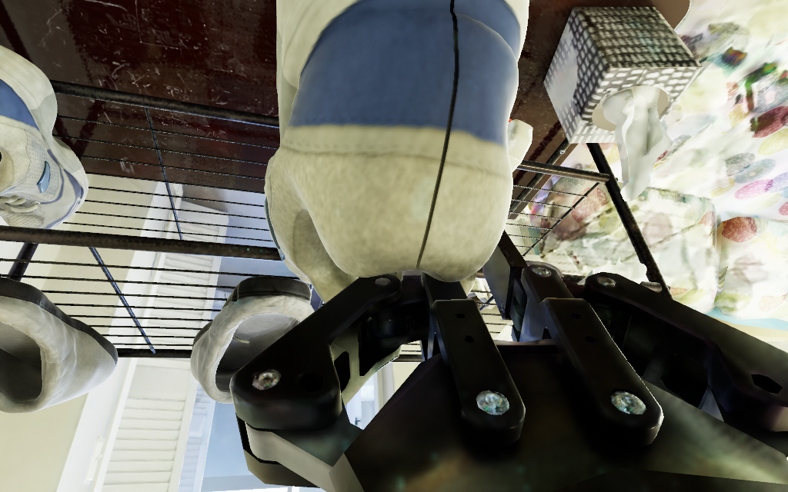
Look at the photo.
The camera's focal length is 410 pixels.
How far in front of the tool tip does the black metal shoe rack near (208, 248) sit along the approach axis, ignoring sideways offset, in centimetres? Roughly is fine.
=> Roughly 16 centimetres ahead of the tips.
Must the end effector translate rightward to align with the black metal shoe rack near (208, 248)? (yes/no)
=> no
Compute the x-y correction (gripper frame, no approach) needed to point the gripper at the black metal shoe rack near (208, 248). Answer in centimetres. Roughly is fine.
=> The gripper should go 19 centimetres to the left and 8 centimetres down.
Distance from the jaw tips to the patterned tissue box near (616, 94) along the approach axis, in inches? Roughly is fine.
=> Close to 14 inches.
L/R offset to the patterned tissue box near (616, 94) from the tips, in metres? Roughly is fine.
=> Around 0.23 metres to the right.
